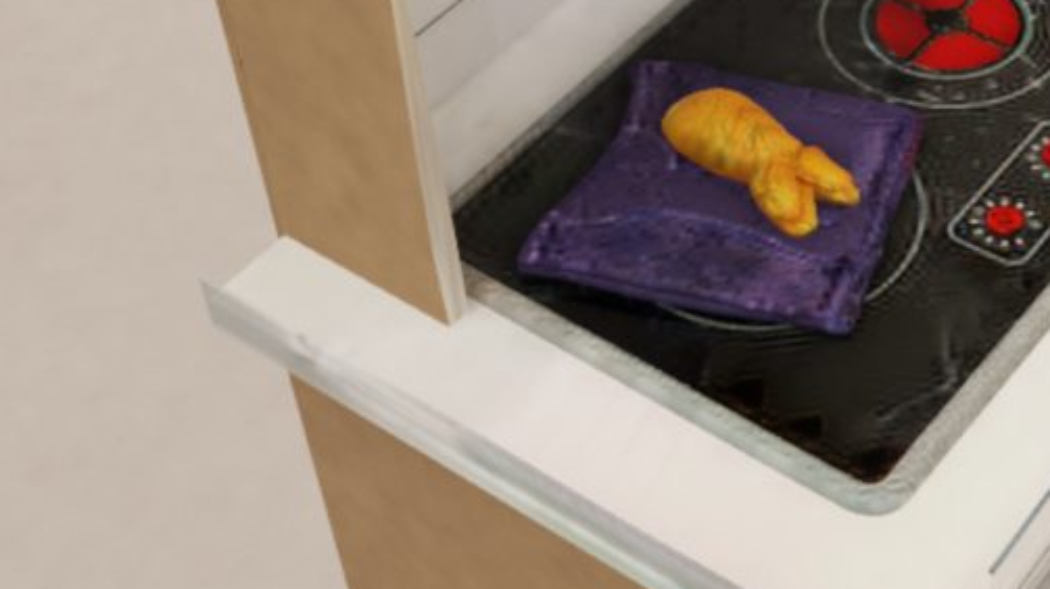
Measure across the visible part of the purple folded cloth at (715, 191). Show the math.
Real size ≈ 10.0 cm
Endpoints: (593, 165), (889, 228)
Size in pixels = √((889 − 593)² + (228 − 165)²) = 303 px
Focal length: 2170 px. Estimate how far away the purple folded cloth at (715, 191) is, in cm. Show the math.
Depth = focal length × real size / size in pixels = 2170 × 10.0 / 303 = 71.6 cm
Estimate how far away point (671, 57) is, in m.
0.774
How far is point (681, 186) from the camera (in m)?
0.713
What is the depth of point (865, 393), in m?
0.658
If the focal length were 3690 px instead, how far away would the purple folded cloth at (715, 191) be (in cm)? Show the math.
Depth = focal length × real size / size in pixels = 3690 × 10.0 / 303 = 121.8 cm
